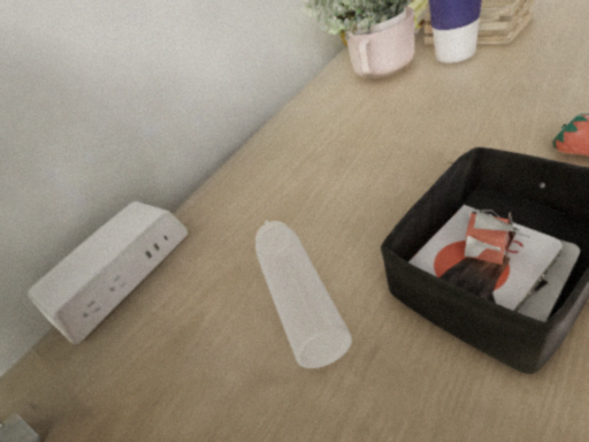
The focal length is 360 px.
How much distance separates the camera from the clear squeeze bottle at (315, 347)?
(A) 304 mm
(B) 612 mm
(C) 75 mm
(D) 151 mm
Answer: A
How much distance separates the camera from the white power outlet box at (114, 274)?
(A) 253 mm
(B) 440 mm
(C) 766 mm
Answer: B
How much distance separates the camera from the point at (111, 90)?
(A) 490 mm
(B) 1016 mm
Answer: A
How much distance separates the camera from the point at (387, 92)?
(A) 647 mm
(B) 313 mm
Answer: A
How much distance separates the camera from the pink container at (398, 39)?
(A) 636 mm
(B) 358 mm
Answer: A
